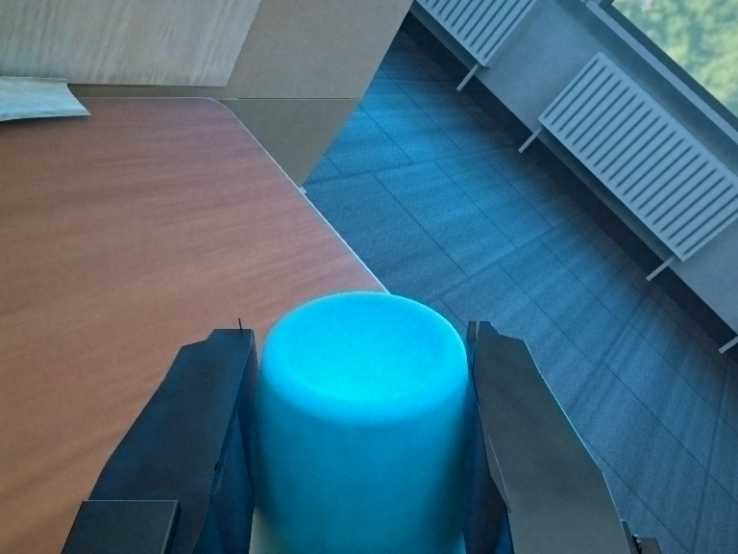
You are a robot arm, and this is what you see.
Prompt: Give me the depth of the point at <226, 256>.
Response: About 0.29 m.

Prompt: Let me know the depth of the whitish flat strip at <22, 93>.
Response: About 0.28 m.

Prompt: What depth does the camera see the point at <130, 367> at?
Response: About 0.22 m.

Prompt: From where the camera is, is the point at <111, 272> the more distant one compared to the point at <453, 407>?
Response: Yes.

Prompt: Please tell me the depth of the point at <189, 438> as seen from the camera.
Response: About 0.09 m.

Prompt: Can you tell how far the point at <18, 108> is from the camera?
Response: About 0.27 m.

